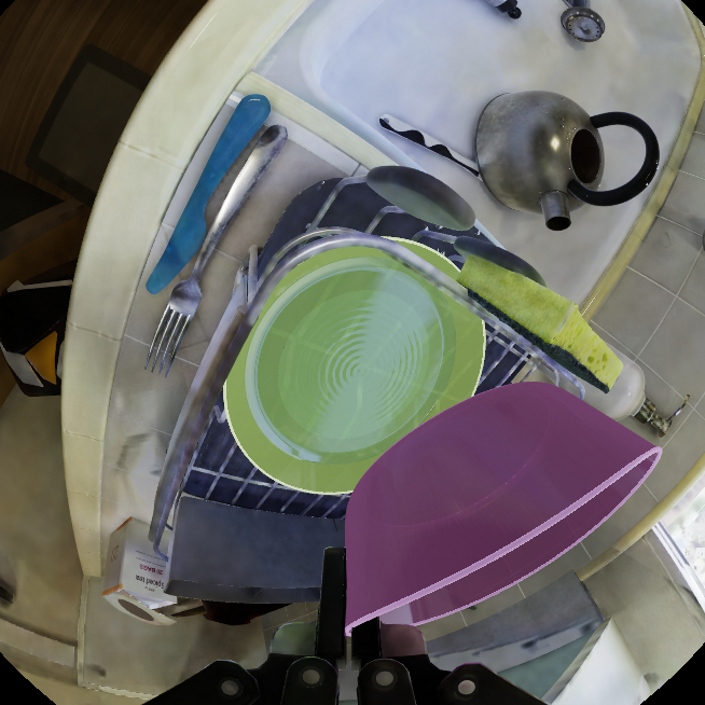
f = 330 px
What depth would a depth sensor at the camera report for the magenta bowl at (496, 515)? Tell me briefly.
It's 54 millimeters away.

I want to know how far the yellow sponge at (509, 298) is from the magenta bowl at (496, 515). Tell me briefly.
It comes to 100 millimeters.

the camera and the silver fork at (264, 156) more than 400 millimeters apart? Yes or no?
No.

Camera distance of the steel kettle at (553, 132)? Tell me briefly.
About 264 millimeters from the camera.

how much farther is the spot at (233, 473) compared to the yellow sponge at (509, 298)
Tell me briefly.
Looks like 233 millimeters.

From the camera, how far is the spot at (666, 276)? Tell me briefly.
That's 294 millimeters.

What's the camera's distance to the spot at (325, 576)? Tell me briefly.
The depth is 78 millimeters.

Range to the spot at (208, 386)? Tell me briefly.
Roughly 145 millimeters.

